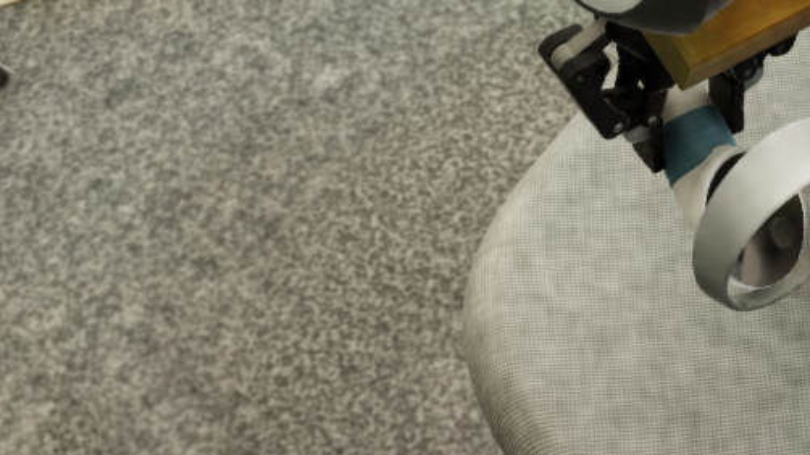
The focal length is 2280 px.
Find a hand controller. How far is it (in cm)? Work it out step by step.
Location: (718, 204)
Edges: (723, 304), (772, 132)
Apparent size = sqrt((772 - 723)^2 + (304 - 132)^2) = 179 px
True size: about 8.5 cm
Distance = focal length * true size / apparent size = 2280 * 8.5 / 179 = 108.3 cm
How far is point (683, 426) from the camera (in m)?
1.257
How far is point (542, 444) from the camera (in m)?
1.266
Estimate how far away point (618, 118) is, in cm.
106.2
